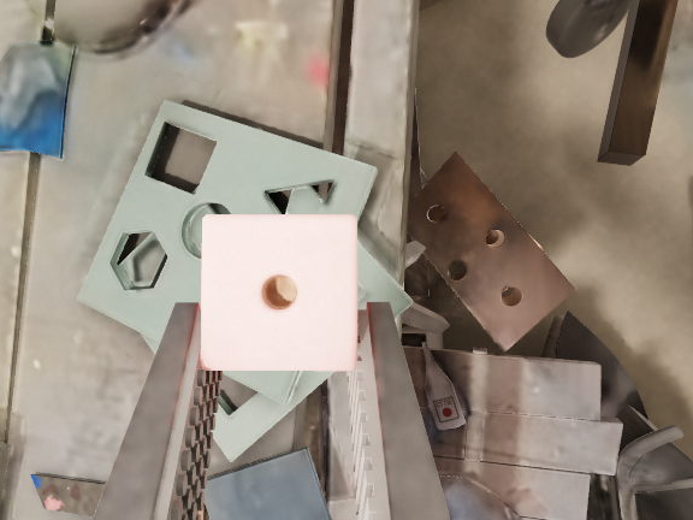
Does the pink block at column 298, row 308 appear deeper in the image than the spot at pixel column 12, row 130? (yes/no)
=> No
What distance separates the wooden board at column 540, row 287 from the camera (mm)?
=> 522mm
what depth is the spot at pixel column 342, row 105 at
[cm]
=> 75.4cm
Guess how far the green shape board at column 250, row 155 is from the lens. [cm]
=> 24.9cm
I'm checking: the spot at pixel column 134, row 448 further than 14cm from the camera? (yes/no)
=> No
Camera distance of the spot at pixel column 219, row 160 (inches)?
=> 9.9in
